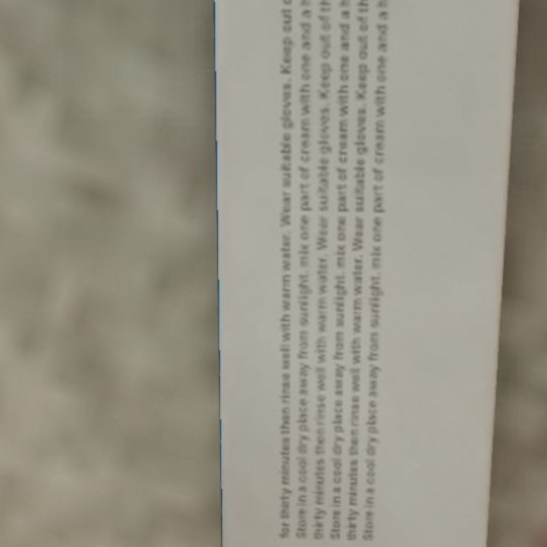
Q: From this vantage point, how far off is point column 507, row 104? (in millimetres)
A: 119
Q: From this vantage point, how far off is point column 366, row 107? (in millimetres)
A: 120
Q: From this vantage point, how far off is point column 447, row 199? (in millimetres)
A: 121
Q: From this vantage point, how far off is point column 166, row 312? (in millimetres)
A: 174
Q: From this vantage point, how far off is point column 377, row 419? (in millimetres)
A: 128
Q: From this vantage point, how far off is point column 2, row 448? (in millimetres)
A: 182
